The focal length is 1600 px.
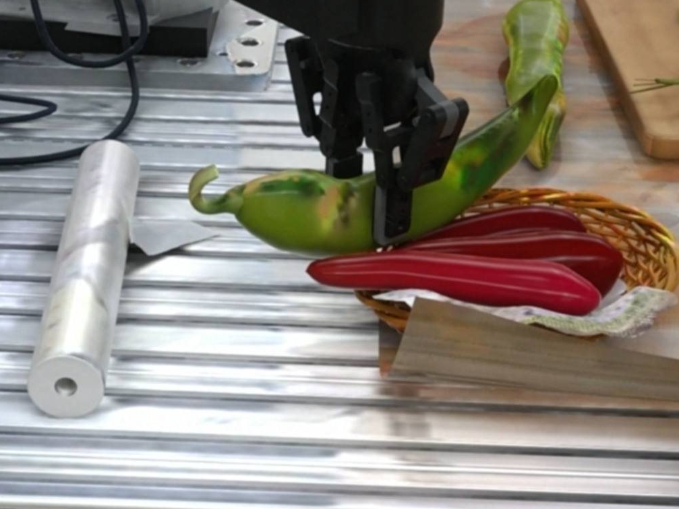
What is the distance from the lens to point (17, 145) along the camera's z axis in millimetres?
1149

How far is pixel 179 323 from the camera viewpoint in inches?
37.25

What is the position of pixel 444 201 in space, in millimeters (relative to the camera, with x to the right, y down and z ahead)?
(63, -32, 960)

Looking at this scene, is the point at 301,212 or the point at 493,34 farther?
the point at 493,34

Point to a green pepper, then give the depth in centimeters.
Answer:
(481, 158), 98.6 centimeters

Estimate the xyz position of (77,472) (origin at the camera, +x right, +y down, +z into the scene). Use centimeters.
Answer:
(-13.4, 11.1, 81.8)

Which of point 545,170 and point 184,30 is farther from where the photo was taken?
point 184,30

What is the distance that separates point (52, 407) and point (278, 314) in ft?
0.54

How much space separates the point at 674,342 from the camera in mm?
944

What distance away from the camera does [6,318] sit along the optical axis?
0.94 m

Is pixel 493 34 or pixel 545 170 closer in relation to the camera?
pixel 545 170

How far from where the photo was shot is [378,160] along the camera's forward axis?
90.4 cm

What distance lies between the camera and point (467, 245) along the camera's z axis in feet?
3.04

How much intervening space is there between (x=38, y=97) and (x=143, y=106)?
0.271 ft

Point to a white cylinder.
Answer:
(75, 309)

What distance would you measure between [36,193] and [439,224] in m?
0.29

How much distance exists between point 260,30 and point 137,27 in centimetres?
12.1

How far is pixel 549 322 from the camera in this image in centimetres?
85.9

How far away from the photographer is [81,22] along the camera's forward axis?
4.085 ft
